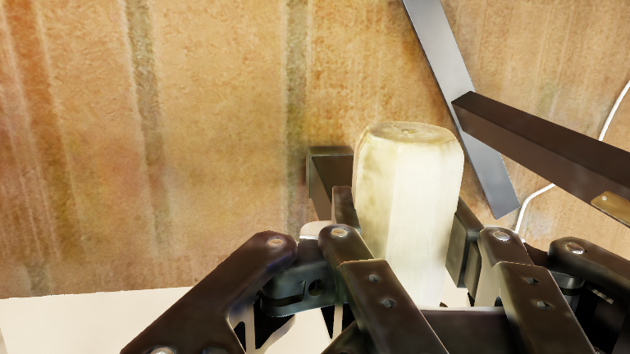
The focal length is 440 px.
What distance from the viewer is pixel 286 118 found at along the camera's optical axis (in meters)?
0.97

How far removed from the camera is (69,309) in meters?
0.41

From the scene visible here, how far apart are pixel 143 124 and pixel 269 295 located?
893 mm

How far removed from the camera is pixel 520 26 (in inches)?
38.27

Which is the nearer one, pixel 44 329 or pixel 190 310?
pixel 190 310

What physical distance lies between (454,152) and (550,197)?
1.17 metres

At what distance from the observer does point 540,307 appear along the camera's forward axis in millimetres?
91

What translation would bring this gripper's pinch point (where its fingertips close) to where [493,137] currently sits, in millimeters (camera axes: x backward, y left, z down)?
(-654, -309, -88)

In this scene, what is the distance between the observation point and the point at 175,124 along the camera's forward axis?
3.078 ft

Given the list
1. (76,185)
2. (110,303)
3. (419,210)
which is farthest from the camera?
(76,185)

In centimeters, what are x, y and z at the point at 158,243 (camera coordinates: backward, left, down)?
(-103.6, 37.2, 15.9)

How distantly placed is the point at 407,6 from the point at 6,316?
0.81 m

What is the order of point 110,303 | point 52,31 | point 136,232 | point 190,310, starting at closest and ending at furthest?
1. point 190,310
2. point 110,303
3. point 52,31
4. point 136,232

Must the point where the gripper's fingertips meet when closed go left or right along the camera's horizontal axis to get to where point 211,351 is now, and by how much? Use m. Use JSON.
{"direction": "left", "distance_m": 0.050}

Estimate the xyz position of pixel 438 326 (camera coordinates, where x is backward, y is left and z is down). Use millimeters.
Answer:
(-94, -27, 32)

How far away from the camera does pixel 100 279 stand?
3.437ft

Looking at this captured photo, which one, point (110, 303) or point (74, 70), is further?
point (74, 70)

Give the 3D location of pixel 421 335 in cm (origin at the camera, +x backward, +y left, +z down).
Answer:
(-8.1, -2.0, 2.9)

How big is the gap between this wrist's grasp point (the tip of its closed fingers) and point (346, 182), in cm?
63.3

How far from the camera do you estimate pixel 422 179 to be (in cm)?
13.4

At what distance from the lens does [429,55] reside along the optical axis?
908 mm

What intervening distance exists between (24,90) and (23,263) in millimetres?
406

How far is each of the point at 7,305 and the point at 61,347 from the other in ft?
0.31

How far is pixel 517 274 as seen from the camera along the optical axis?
0.331ft

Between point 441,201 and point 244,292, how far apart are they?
0.232 feet

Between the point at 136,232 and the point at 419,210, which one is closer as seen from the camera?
the point at 419,210

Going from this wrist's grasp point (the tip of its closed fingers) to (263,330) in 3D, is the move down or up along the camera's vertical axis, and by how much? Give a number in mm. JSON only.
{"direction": "down", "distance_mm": 30}
